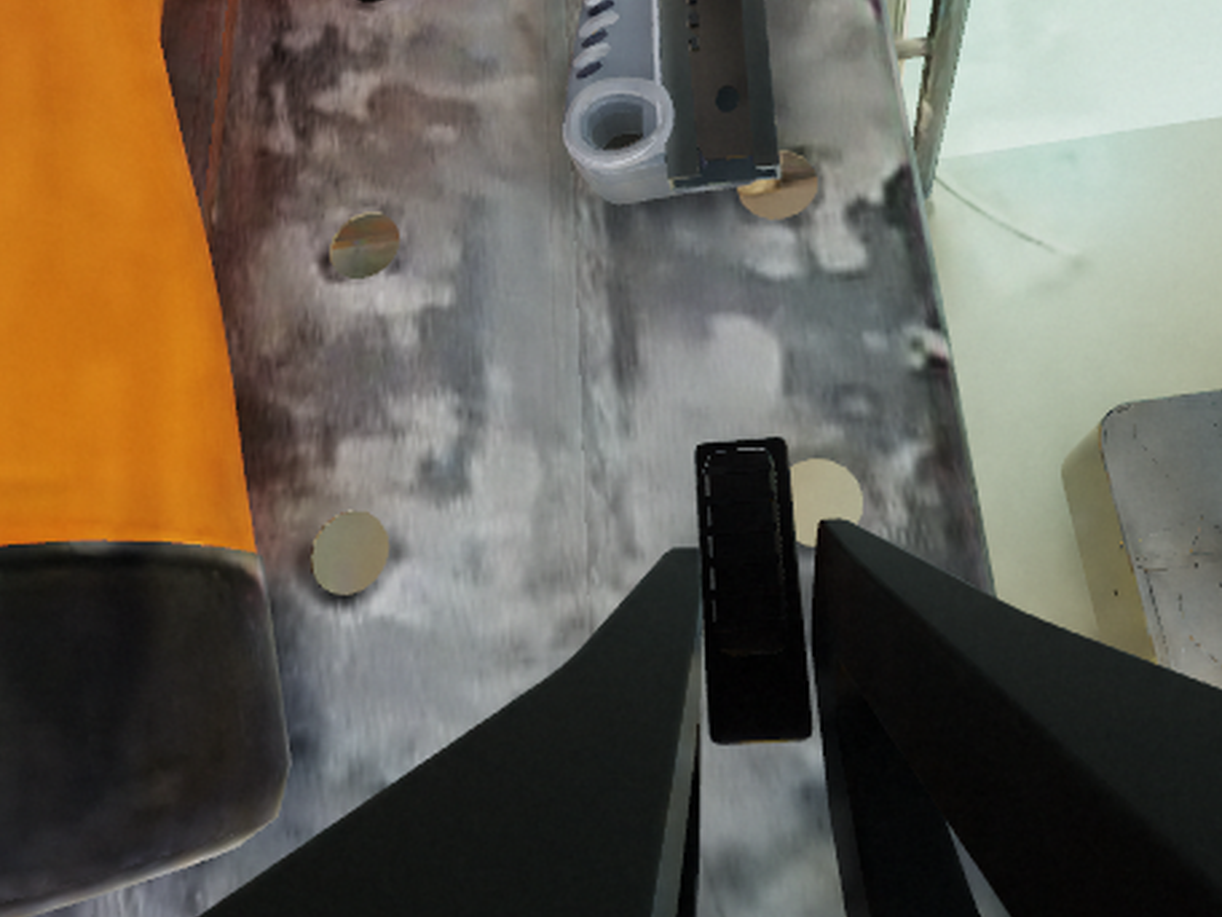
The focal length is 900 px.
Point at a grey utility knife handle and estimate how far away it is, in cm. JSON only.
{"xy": [620, 46], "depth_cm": 14.0}
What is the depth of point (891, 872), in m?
0.066
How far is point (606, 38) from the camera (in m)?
0.141
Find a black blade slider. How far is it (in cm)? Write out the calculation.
Pixel: (775, 679)
Opposite edges: (742, 439), (761, 742)
Apparent size = √((761 - 742)² + (742 - 439)²) = 304 px
True size ≈ 2.9 cm
Depth = focal length · true size / apparent size = 900 · 2.9 / 304 = 8.6 cm
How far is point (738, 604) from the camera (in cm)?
8.5
